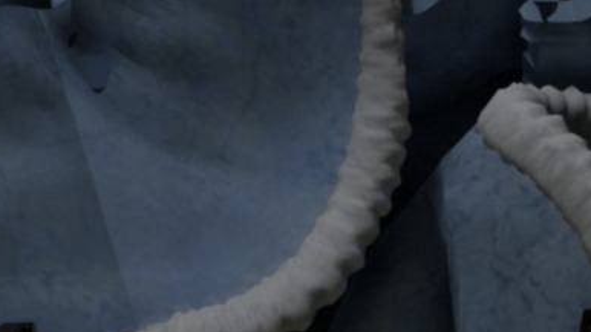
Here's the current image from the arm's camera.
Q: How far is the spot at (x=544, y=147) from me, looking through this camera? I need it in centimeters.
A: The depth is 16.4 cm.
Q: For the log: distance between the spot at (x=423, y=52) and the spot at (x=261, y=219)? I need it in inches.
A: Somewhere around 1.8 in.
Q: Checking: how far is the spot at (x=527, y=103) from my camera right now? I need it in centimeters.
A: The depth is 16.9 cm.
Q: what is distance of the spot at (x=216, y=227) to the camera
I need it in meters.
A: Estimated at 0.172 m.
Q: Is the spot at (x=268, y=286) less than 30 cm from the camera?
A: yes
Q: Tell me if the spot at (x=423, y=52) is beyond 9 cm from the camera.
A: yes
